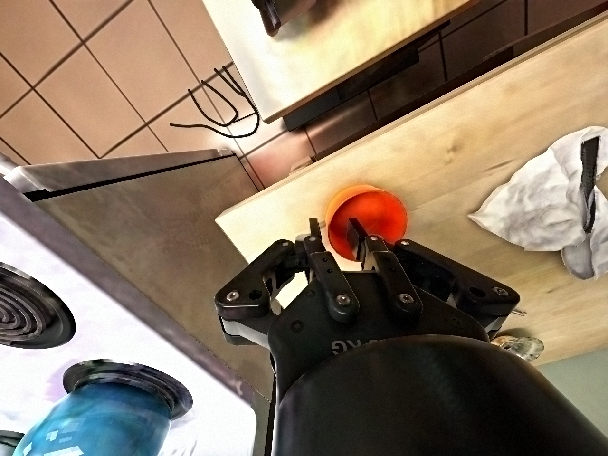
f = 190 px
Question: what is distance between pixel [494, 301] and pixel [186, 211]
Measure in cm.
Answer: Roughly 55.6 cm

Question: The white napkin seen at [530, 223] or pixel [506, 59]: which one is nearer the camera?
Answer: The white napkin seen at [530, 223]

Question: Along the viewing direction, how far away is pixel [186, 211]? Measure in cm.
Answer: Roughly 47.6 cm

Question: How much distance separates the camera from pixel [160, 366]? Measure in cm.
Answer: Roughly 32.8 cm

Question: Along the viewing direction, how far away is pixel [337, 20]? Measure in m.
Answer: Roughly 0.185 m

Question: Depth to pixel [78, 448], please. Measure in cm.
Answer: Roughly 26.2 cm

